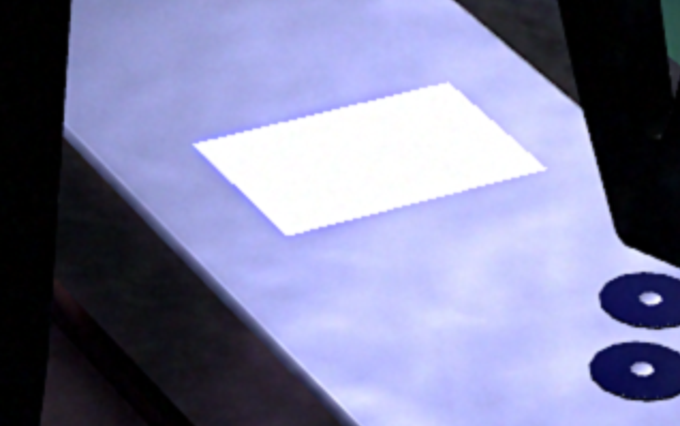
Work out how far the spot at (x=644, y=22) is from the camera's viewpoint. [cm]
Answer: 48.5
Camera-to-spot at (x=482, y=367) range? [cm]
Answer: 58.5
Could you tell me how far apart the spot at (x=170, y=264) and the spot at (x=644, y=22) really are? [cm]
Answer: 13.8
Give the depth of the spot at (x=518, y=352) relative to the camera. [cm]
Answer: 58.9
